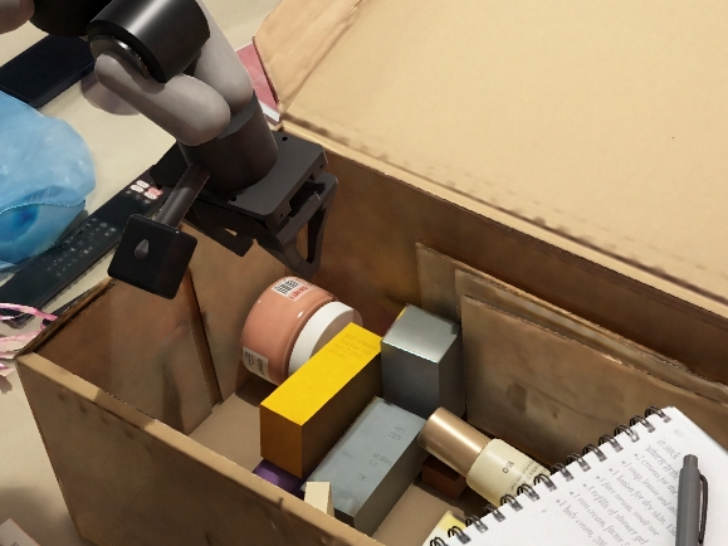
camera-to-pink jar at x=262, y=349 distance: 113 cm
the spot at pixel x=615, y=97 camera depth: 105 cm
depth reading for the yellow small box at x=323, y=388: 105 cm
